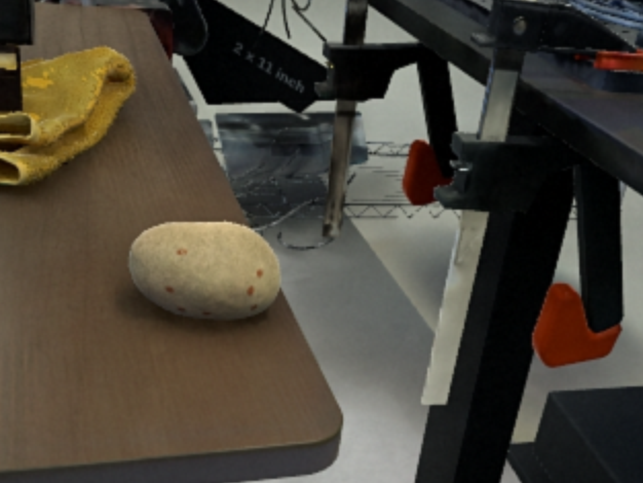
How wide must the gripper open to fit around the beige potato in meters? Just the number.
0.039
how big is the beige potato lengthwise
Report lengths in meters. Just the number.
0.060
